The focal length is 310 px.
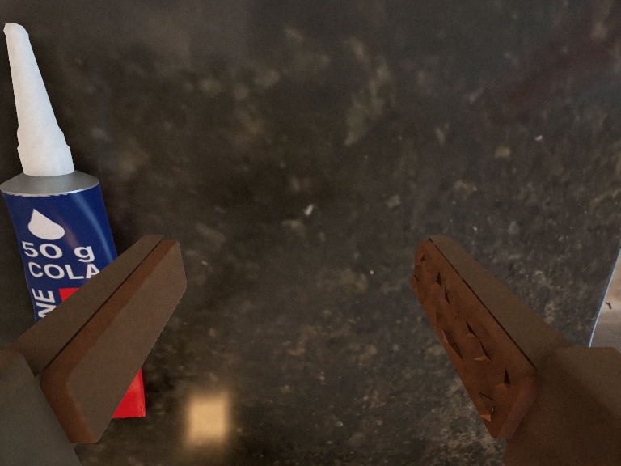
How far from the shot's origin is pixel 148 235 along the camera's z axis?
6.6 centimetres

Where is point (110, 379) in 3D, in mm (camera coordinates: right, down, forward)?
(-27, 20, 42)

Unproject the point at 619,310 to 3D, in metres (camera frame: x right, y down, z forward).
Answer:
(0.376, 0.094, 0.376)

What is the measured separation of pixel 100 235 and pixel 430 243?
123 millimetres

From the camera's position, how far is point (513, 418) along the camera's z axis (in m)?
0.04

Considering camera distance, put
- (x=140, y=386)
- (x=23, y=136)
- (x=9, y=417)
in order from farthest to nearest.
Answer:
(x=140, y=386), (x=23, y=136), (x=9, y=417)

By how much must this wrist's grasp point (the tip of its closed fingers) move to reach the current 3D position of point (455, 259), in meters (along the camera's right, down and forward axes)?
(0.030, -0.002, -0.011)

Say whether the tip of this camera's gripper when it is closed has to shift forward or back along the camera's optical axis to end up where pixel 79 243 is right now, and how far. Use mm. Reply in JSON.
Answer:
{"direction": "forward", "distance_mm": 51}

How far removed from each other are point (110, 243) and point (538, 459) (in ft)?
0.47

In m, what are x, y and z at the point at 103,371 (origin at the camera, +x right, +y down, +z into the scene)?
(-0.027, 0.018, 0.041)

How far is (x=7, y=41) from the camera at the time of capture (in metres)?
0.10

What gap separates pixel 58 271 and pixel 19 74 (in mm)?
71

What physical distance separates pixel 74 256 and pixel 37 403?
0.11 m

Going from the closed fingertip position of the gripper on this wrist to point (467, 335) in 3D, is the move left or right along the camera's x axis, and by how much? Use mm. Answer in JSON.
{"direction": "right", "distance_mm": 26}

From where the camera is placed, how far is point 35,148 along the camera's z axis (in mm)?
105

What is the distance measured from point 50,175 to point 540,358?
14.5cm

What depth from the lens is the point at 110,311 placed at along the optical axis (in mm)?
45

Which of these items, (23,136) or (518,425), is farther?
(23,136)

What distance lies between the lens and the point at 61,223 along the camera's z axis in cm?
11.4

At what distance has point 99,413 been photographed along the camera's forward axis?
4.0 centimetres

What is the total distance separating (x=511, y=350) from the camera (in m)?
0.04

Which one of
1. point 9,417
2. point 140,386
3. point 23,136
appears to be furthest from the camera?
point 140,386

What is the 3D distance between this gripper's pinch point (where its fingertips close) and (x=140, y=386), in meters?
0.14

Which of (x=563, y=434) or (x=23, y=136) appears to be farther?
(x=23, y=136)

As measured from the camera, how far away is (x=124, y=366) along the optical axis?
46 mm

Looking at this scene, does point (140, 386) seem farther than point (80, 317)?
Yes
